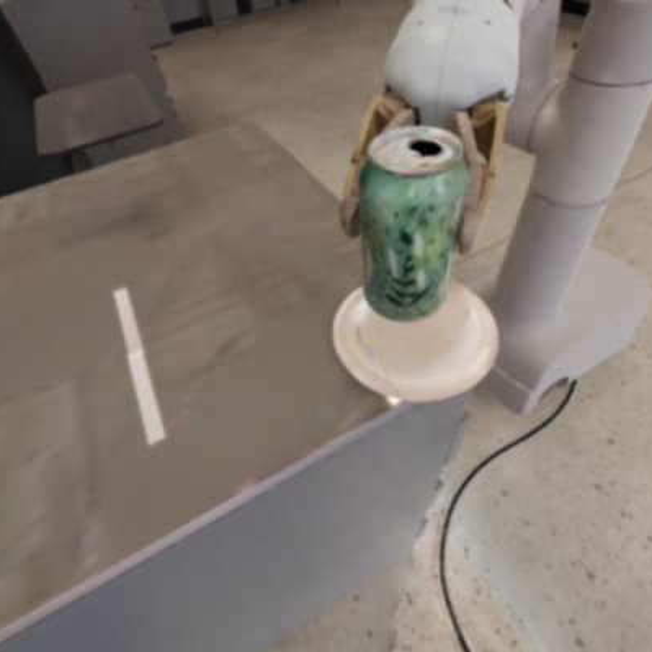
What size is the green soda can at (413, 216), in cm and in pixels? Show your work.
Real size ~ 12.9 cm
Edges: (413, 126), (413, 321)
Size in the image = 321 - 126 = 195 px
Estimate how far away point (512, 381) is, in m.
1.094
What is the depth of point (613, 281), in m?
1.127
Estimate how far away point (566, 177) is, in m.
0.735
